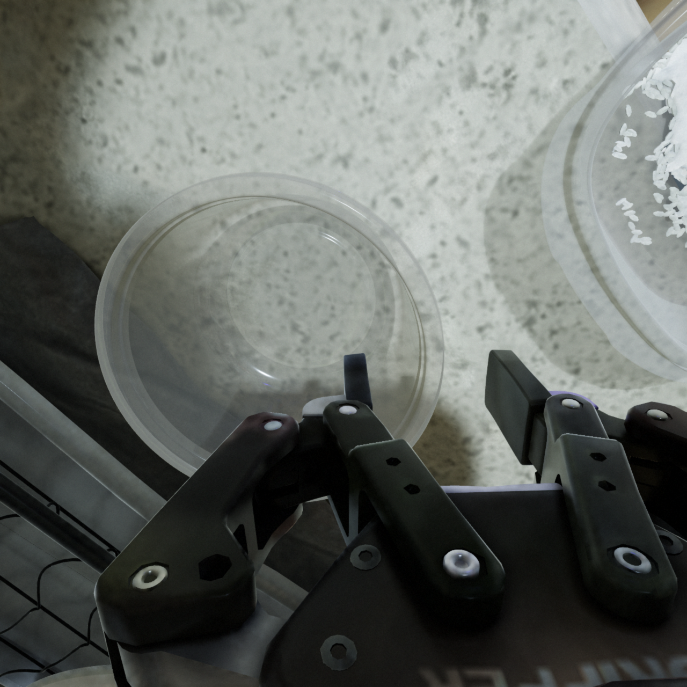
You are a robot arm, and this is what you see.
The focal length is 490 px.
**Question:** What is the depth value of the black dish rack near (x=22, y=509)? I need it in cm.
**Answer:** 22.4 cm

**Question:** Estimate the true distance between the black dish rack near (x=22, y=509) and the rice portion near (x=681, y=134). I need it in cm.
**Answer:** 33.4 cm

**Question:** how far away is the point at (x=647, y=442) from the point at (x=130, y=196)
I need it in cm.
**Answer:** 24.2 cm

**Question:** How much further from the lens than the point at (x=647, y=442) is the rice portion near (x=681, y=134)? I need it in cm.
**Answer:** 9.3 cm

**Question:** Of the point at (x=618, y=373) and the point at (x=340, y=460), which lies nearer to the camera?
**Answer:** the point at (x=340, y=460)

